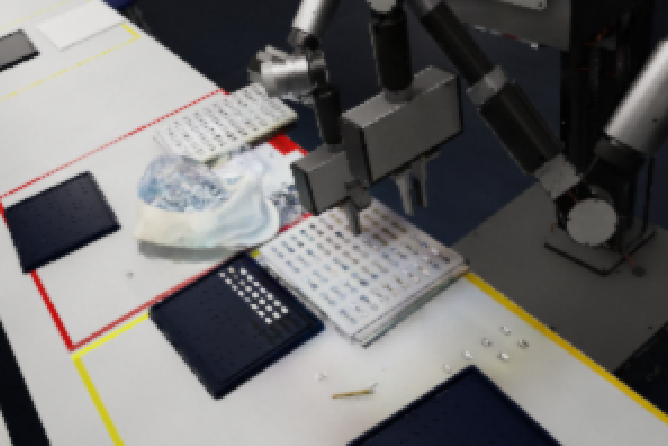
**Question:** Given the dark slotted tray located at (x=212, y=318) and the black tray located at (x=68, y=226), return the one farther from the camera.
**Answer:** the black tray

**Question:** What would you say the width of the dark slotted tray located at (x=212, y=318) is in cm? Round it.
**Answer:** 20 centimeters

